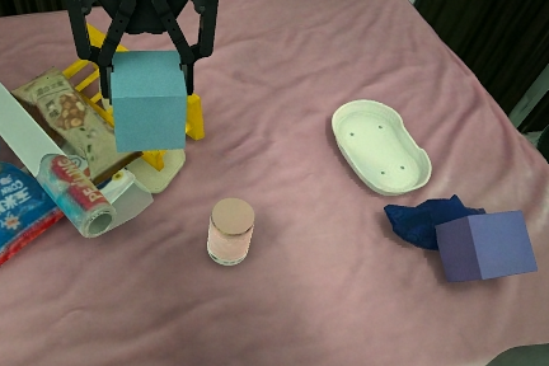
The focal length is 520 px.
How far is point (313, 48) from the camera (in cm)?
87.3
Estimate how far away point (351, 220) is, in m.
0.68
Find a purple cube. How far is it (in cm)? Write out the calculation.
Pixel: (458, 239)
Opposite edges: (480, 215), (491, 278)
Span in pixels = sqrt((491 - 480)^2 + (278 - 215)^2) = 64 px
Actual span ≈ 7.0 cm
Distance from the camera = focal length * actual span / span in pixels = 520 * 7.0 / 64 = 56.9 cm
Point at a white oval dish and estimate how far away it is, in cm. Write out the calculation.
Pixel: (385, 163)
Opposite edges: (348, 103), (410, 190)
Span in pixels = sqrt((410 - 348)^2 + (190 - 103)^2) = 107 px
Actual span ≈ 16.1 cm
Distance from the camera = focal length * actual span / span in pixels = 520 * 16.1 / 107 = 78.2 cm
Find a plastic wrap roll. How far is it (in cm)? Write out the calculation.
Pixel: (61, 182)
Opposite edges: (27, 169), (55, 145)
Span in pixels = sqrt((55 - 27)^2 + (169 - 145)^2) = 37 px
Actual span ≈ 4.4 cm
Distance from the camera = focal length * actual span / span in pixels = 520 * 4.4 / 37 = 61.8 cm
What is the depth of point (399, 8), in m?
0.96
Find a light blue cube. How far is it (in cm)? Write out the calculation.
Pixel: (150, 106)
Opposite edges: (148, 50), (148, 151)
Span in pixels = 151 - 50 = 101 px
Actual span ≈ 9.9 cm
Distance from the camera = focal length * actual span / span in pixels = 520 * 9.9 / 101 = 51.0 cm
